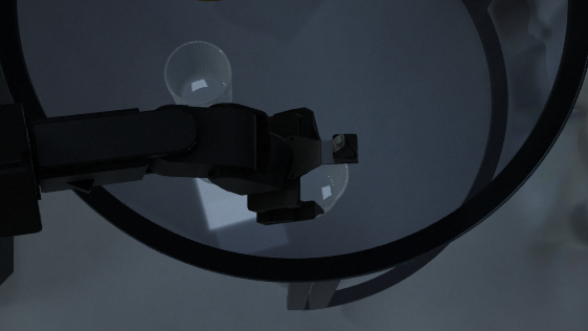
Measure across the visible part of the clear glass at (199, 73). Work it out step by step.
Real span ~ 7.9 cm
Edge pixels: (164, 73), (232, 73)
Span in pixels = 232 - 164 = 68 px
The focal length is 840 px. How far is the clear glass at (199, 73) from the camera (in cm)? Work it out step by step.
Distance = focal length * real span / span in pixels = 840 * 7.9 / 68 = 97.6 cm
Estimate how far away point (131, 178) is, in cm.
82.8
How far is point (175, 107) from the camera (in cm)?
80.5
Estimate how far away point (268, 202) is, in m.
0.906
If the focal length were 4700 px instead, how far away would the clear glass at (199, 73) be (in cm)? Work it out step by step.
Distance = focal length * real span / span in pixels = 4700 * 7.9 / 68 = 546.0 cm
